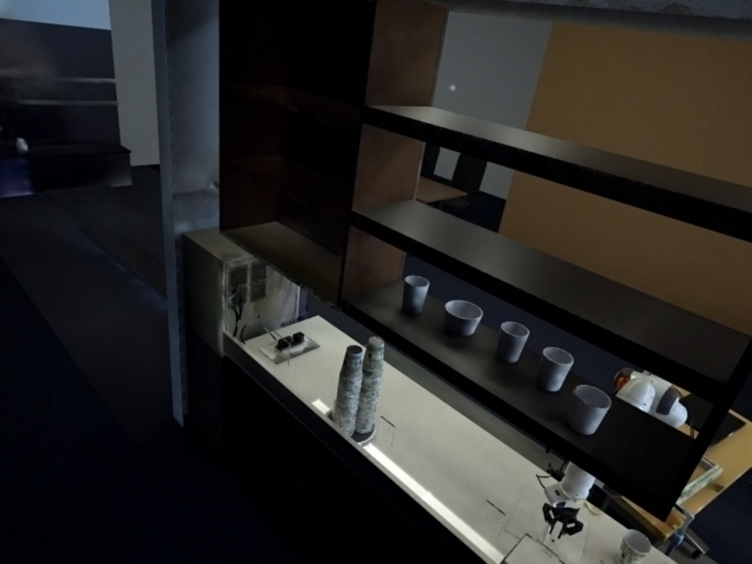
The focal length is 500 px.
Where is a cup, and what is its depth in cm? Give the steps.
Pixel: (559, 366)
Edge pixels: (549, 390), (560, 349)
Size in pixels = √((560 - 549)² + (390 - 349)²) = 42 px
Physical size ≈ 12.2 cm
Distance = focal length × physical size / size in pixels = 500 × 12.2 / 42 = 145.2 cm
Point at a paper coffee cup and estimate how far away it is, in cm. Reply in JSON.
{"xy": [640, 547], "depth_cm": 169.2}
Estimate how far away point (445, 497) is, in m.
1.85
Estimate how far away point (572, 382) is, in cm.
146.2
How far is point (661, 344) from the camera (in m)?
1.07
